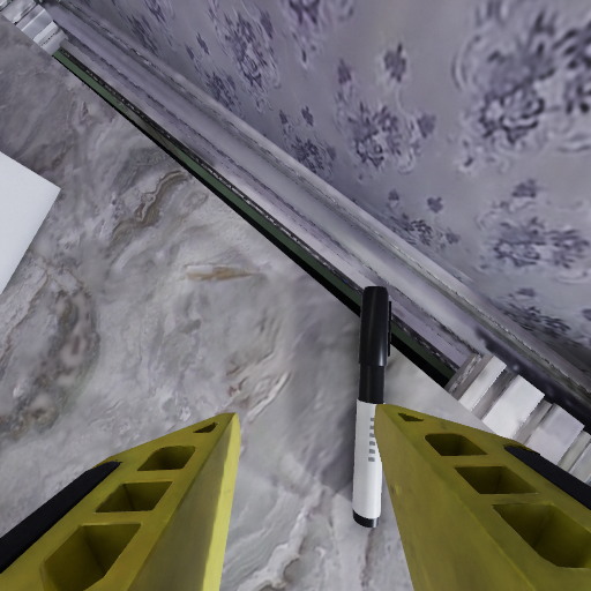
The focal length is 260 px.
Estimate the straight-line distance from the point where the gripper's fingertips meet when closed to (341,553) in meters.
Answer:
0.14

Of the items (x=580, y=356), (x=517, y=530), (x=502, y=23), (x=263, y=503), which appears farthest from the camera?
(x=580, y=356)

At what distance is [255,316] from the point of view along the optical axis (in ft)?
0.62

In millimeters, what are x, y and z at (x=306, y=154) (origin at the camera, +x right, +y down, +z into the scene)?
(10, -130, 243)

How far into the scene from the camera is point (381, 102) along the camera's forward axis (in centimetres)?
14.8

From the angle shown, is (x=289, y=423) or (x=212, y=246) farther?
(x=212, y=246)

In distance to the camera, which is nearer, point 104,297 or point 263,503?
point 263,503

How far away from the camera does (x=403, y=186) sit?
188 millimetres

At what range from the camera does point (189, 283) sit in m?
0.20

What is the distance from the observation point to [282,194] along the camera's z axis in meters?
0.26

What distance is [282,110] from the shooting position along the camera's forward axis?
217 mm

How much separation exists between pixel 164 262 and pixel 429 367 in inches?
9.98

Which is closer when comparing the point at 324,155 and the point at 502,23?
the point at 502,23

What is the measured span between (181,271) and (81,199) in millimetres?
111

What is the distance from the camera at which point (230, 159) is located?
0.28 metres

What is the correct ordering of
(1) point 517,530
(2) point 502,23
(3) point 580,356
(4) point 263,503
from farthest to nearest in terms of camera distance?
(3) point 580,356, (4) point 263,503, (2) point 502,23, (1) point 517,530

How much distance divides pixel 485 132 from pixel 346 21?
0.09 m

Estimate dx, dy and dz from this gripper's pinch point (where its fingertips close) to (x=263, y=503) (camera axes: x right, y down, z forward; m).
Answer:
(-0.024, 0.091, 0.079)

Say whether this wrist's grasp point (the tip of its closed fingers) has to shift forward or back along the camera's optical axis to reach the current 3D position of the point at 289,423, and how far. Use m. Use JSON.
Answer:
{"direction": "forward", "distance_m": 0.086}

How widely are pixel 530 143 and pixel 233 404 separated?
21.3 centimetres

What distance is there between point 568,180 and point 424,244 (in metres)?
0.11

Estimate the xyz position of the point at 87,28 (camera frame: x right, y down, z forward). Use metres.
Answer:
(-0.245, -0.315, 0.310)

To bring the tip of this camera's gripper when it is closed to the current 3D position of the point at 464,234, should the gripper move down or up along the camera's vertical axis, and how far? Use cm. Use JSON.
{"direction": "up", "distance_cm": 8.6}

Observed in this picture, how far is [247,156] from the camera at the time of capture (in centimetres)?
26.5

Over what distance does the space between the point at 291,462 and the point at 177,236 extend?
183 millimetres

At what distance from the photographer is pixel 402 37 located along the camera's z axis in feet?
0.38

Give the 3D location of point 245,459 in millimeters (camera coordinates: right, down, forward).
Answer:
(-33, 110, 175)
